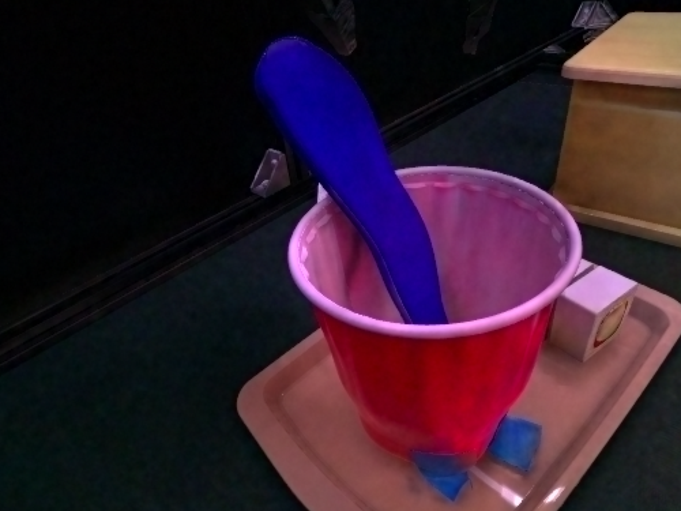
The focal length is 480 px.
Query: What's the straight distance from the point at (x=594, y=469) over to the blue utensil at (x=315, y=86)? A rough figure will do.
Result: Roughly 20 cm.
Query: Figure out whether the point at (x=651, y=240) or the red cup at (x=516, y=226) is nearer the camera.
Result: The red cup at (x=516, y=226), by the look of it.
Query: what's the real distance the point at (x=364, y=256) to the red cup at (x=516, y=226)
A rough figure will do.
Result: That's roughly 7 cm.
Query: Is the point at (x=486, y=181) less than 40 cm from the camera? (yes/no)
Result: yes
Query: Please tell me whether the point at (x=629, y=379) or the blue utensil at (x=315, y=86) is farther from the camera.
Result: The point at (x=629, y=379), by depth.
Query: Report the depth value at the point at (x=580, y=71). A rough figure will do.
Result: Maybe 31 cm.
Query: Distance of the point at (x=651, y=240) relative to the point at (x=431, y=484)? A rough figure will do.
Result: Close to 24 cm.
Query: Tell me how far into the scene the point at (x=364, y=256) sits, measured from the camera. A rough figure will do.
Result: It's 22 cm away.
